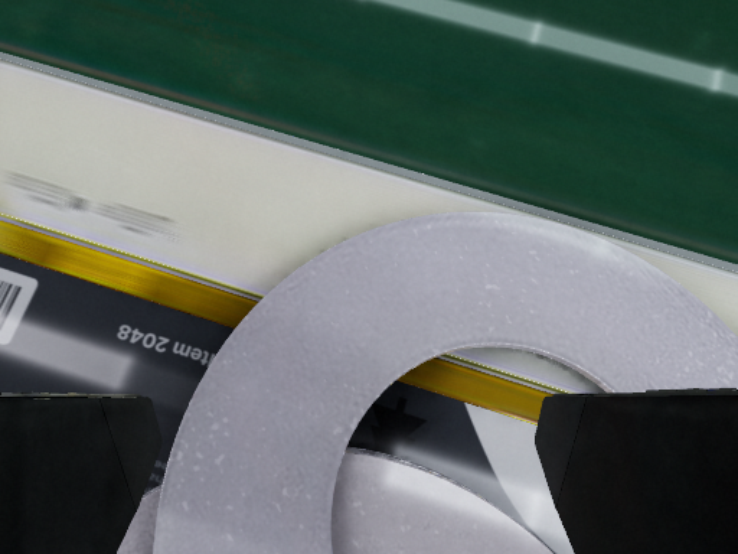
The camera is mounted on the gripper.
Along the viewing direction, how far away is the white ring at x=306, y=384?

0.168 m

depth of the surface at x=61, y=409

0.070 m

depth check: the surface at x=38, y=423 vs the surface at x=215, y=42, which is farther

the surface at x=215, y=42

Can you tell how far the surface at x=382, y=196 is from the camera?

0.204 m

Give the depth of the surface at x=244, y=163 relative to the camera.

0.207 m

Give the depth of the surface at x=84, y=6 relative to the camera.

0.231 m

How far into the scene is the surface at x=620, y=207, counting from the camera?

0.208 m

